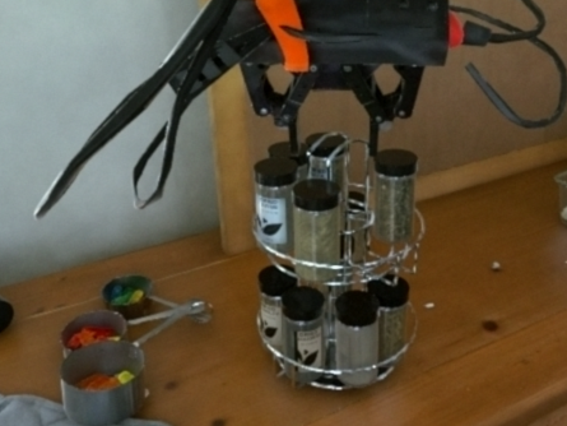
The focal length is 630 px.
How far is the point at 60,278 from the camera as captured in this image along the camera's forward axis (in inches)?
34.23

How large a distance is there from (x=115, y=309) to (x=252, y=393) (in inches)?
8.18

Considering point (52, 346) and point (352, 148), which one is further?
point (352, 148)

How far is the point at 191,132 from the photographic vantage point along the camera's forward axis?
92.3cm

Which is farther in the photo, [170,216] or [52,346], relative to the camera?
[170,216]

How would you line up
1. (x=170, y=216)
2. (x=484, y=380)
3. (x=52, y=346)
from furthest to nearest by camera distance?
(x=170, y=216), (x=52, y=346), (x=484, y=380)

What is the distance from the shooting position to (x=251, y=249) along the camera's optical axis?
0.921m

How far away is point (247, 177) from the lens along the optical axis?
34.33 inches

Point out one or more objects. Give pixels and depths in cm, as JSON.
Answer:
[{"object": "large steel measuring cup", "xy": [102, 411], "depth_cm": 63.1}, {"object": "glass jar", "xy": [320, 242], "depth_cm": 58.1}]

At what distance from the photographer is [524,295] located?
0.820 m

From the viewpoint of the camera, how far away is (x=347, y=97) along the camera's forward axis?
0.898 metres

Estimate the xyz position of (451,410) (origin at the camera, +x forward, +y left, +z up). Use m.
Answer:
(0.661, -0.172, -0.199)

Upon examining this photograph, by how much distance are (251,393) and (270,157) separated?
0.250 meters

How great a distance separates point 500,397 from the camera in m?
0.674

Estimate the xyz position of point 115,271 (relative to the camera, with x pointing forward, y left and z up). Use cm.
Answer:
(88.3, 23.1, -7.8)

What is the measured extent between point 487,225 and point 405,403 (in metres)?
0.398

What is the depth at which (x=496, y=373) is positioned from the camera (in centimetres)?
70.4

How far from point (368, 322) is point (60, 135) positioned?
18.97 inches
